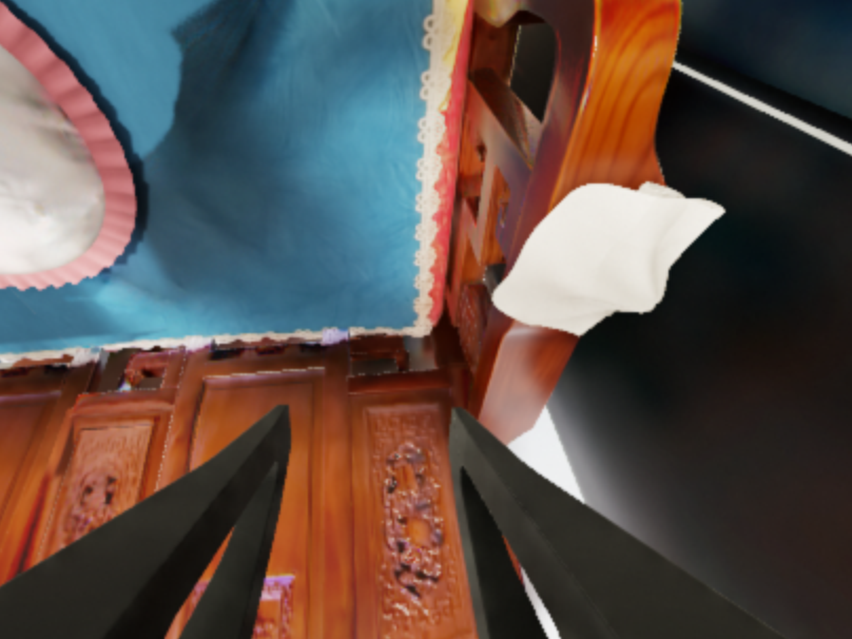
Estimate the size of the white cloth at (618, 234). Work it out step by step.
Physical span ≈ 12.4 cm
Edge pixels: (552, 326), (656, 183)
Span in pixels = √((656 - 552)² + (326 - 183)²) = 177 px
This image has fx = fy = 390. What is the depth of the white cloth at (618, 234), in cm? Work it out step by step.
Depth = focal length · physical span / span in pixels = 390 · 12.4 / 177 = 27.3 cm
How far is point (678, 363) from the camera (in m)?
0.386
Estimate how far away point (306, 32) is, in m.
0.386
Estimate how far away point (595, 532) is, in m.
0.055
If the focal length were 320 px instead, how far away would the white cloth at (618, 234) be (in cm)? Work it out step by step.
Depth = focal length · physical span / span in pixels = 320 · 12.4 / 177 = 22.4 cm
